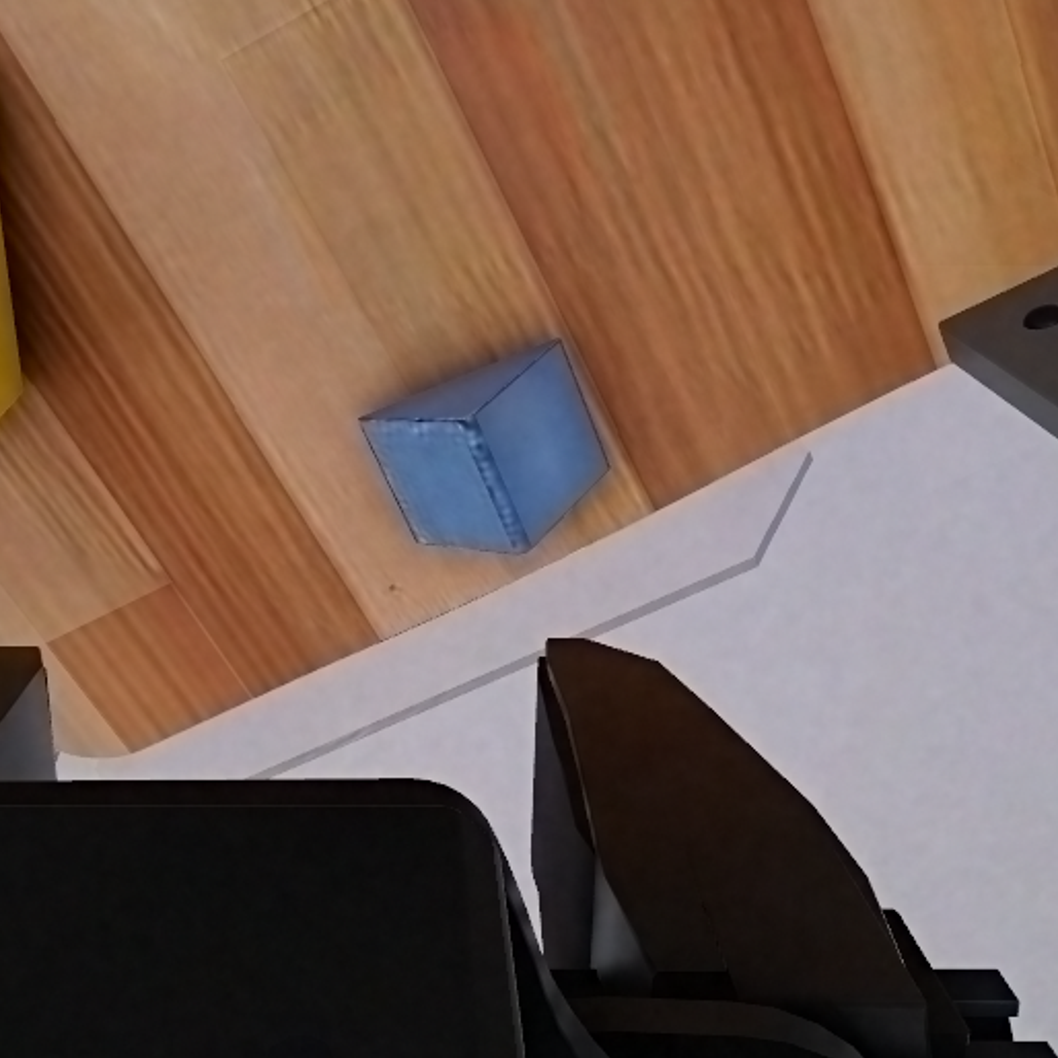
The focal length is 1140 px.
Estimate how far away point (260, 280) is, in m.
0.201
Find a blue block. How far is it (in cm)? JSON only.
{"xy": [503, 441], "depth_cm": 19.6}
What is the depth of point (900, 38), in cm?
18.8
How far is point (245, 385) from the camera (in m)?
0.209
